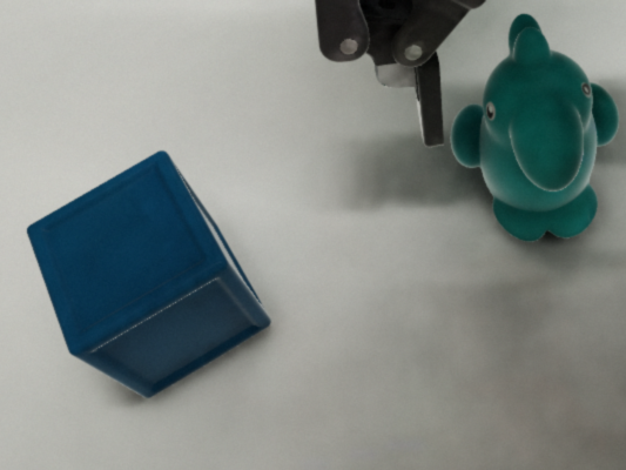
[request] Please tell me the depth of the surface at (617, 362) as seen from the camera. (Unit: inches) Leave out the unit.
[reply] 8.3
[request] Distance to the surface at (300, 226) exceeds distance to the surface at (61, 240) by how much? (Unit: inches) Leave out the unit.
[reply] 1.8
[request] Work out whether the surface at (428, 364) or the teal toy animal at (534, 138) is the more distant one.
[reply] surface at (428, 364)
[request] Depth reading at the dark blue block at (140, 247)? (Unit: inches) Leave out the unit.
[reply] 8.3
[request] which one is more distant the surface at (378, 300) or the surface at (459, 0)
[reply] surface at (378, 300)
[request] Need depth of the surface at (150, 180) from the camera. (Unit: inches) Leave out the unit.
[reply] 8.7
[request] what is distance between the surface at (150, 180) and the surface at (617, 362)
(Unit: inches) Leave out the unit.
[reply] 6.6
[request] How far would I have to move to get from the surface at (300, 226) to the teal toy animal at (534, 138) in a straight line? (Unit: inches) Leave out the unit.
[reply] 4.2
